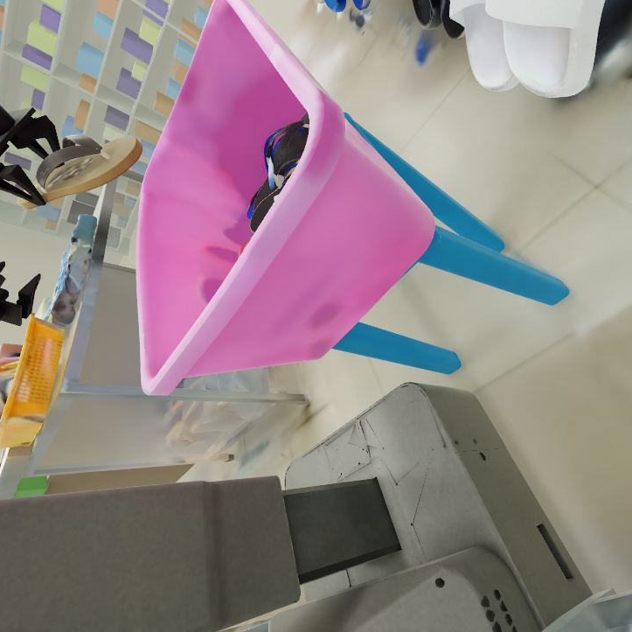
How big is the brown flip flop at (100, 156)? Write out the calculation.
Real size ≈ 15.9 cm
Endpoints: (35, 175), (142, 145)
Size in the image = √((142 - 35)² + (175 - 145)²) = 111 px
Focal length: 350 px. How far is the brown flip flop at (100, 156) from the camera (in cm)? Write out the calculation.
Distance from the camera = focal length × real size / size in the image = 350 × 15.9 / 111 = 50.1 cm
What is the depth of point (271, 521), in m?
0.494
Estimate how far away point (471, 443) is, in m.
0.625
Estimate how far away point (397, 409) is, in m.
0.692
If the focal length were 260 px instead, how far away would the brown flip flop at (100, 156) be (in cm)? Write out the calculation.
Distance from the camera = focal length × real size / size in the image = 260 × 15.9 / 111 = 37.2 cm
